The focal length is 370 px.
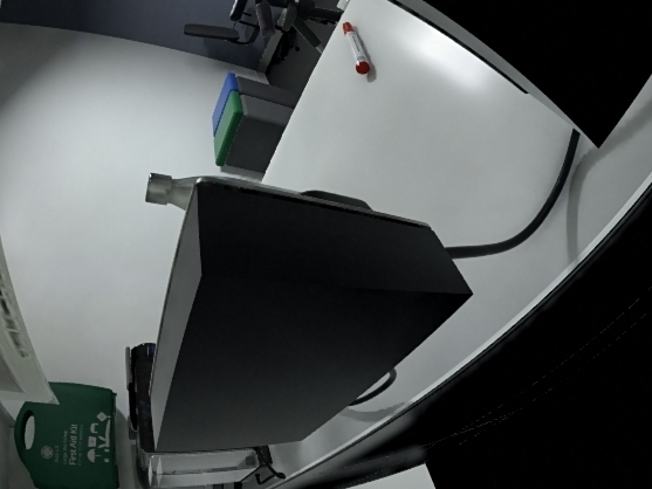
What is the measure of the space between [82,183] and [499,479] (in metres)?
2.28

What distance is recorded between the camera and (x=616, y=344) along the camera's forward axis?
2.642 ft

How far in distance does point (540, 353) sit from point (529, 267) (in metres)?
0.21

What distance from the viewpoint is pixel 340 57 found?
0.56 metres

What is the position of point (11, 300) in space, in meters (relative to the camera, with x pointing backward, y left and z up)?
(-0.096, 0.113, -0.020)

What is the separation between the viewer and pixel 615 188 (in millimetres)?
195

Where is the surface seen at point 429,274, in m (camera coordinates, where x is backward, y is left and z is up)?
(-0.108, -0.031, -0.009)

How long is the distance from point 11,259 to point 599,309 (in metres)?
1.79

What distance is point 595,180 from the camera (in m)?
0.21

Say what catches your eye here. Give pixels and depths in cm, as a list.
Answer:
- water tank (164,468): 50.2 cm

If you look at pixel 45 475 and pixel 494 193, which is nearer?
pixel 494 193

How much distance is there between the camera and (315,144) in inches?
23.30

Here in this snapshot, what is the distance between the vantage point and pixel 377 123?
0.45 metres

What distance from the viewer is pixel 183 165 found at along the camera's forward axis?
2076 mm

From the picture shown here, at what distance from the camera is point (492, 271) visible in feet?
0.93

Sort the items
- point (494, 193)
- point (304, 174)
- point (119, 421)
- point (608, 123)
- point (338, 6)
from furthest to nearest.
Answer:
point (119, 421)
point (338, 6)
point (304, 174)
point (494, 193)
point (608, 123)

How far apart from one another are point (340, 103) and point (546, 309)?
42.3 cm

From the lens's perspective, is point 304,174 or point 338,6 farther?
point 338,6
